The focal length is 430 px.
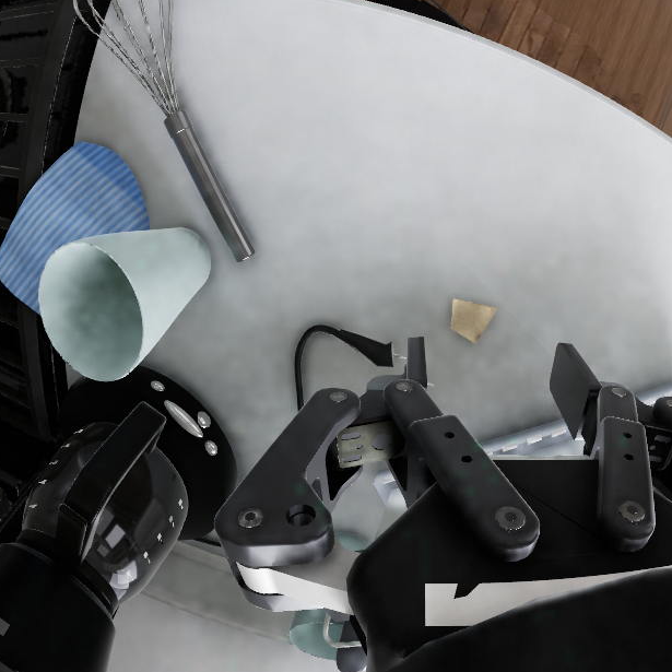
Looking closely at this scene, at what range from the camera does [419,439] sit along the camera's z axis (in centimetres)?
9.4

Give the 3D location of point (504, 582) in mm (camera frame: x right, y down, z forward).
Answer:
(27, 42, 60)

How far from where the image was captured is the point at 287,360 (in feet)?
1.208

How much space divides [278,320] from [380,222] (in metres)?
0.116

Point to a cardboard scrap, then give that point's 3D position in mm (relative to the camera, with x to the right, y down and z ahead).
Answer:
(470,314), at (104, -18, 323)

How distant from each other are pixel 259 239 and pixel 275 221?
0.066ft

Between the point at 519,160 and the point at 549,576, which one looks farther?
the point at 519,160

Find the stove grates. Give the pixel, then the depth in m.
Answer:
(28,178), 0.307 m

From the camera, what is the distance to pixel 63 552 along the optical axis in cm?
24.8

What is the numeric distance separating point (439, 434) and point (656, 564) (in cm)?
5.5

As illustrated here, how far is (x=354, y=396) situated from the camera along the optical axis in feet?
0.385

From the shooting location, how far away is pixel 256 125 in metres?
0.296

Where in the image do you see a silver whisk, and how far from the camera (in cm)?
(214, 205), 30.3 cm

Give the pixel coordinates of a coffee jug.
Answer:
(121,514)

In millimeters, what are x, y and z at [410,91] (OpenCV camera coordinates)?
(45, -175, 269)

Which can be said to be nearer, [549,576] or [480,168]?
[549,576]

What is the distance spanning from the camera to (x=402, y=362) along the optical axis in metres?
0.351

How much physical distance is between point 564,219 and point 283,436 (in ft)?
0.918

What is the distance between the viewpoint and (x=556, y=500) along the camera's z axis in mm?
76

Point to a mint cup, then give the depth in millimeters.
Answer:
(102,331), 283 millimeters

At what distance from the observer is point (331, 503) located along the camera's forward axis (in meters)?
0.110

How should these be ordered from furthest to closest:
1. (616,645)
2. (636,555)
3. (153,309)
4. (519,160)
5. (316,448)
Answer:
(519,160) > (153,309) > (316,448) > (636,555) > (616,645)
